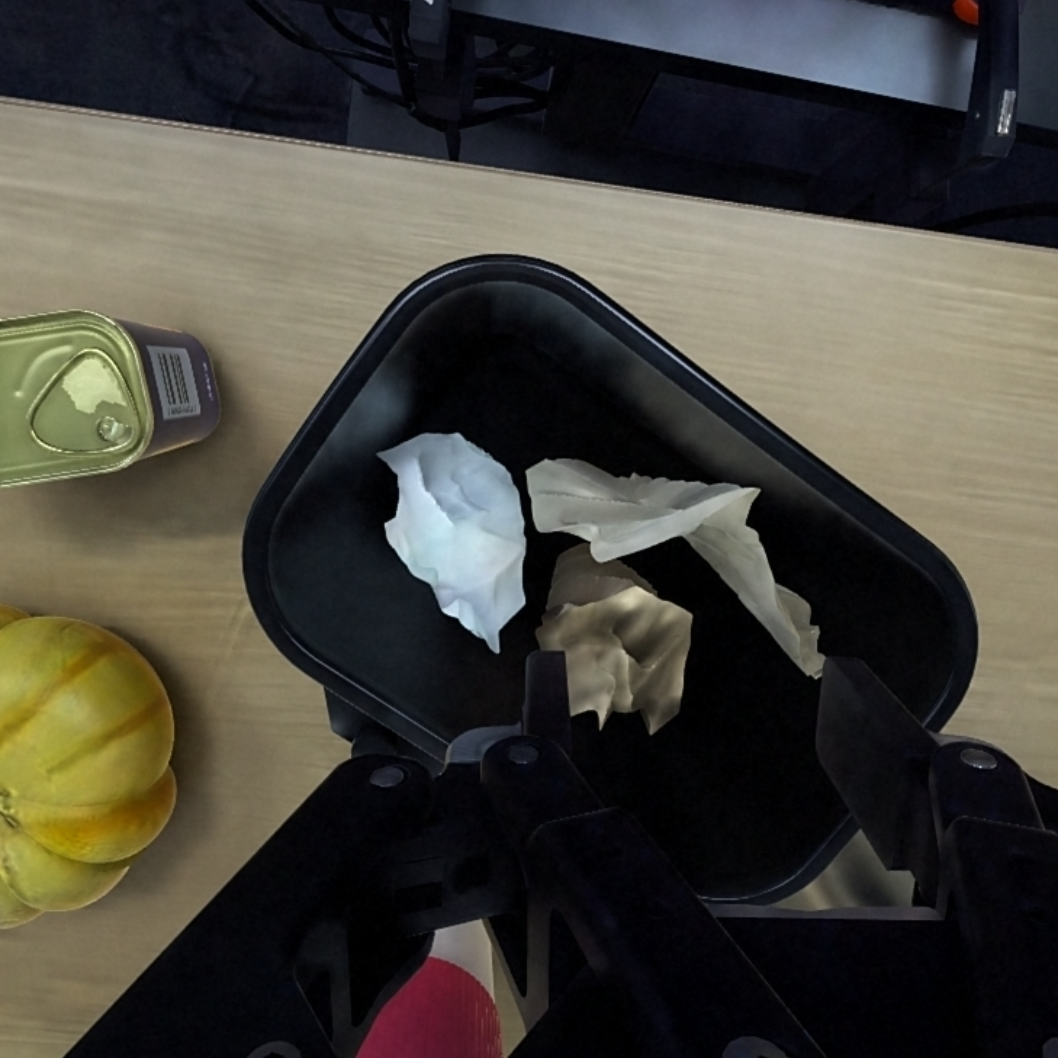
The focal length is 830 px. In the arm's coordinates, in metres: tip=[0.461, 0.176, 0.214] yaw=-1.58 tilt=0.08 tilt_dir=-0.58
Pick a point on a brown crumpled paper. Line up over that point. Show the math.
Brown crumpled paper: pixel (640, 637)
Going straight down, the gripper lands at: (587, 508)
Gap right in the picture ≈ 0.006 m
Gap up in the picture ≈ -0.021 m
Picture right, in the arm's axes = (cos(yaw), sin(yaw)) = (cos(-1.58), sin(-1.58)) = (-0.009, -1.000)
Picture up, in the arm's axes = (-sin(yaw), cos(yaw)) = (1.000, -0.009)
Move = gap right × picture right + gap up × picture up = 0.006 × (-0.009, -1.000) + (-0.021) × (1.000, -0.009) = (-0.021, -0.006) m
Target = tip + move = (0.461, 0.176) + (-0.021, -0.006) = (0.440, 0.170) m
Distance to move = √((-0.021)² + (-0.006)²) = 0.022 m
Already lined up (within 0.02 m)? 0.022 ≥ 0.02, so no
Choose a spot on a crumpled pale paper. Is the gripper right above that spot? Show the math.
Crumpled pale paper: pixel (633, 508)
Going straight down, the gripper lands at: (587, 508)
Gap right in the picture ≈ 0.001 m
Gap up in the picture ≈ 0.023 m
Picture right, in the arm's axes = (cos(yaw), sin(yaw)) = (cos(-1.58), sin(-1.58)) = (-0.009, -1.000)
Picture up, in the arm's axes = (-sin(yaw), cos(yaw)) = (1.000, -0.009)
Move = gap right × picture right + gap up × picture up = 0.001 × (-0.009, -1.000) + 0.023 × (1.000, -0.009) = (0.023, -0.001) m
Target = tip + move = (0.461, 0.176) + (0.023, -0.001) = (0.484, 0.175) m
Distance to move = √(0.023² + (-0.001)²) = 0.023 m
Lined up (within 0.02 m)? 0.023 ≥ 0.02, so no
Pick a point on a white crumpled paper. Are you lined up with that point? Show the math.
White crumpled paper: pixel (476, 547)
Going straight down, the gripper lands at: (587, 508)
Gap right in the picture ≈ -0.046 m
Gap up in the picture ≈ 0.009 m (measured parallel to the ground, though from here the point appears below the landing spot)
Picture right, in the arm's axes = (cos(yaw), sin(yaw)) = (cos(-1.58), sin(-1.58)) = (-0.009, -1.000)
Picture up, in the arm's axes = (-sin(yaw), cos(yaw)) = (1.000, -0.009)
Move = gap right × picture right + gap up × picture up = -0.046 × (-0.009, -1.000) + 0.009 × (1.000, -0.009) = (0.009, 0.046) m
Target = tip + move = (0.461, 0.176) + (0.009, 0.046) = (0.470, 0.222) m
Distance to move = √(0.009² + 0.046²) = 0.047 m
Lined up (within 0.02 m)? 0.047 ≥ 0.02, so no
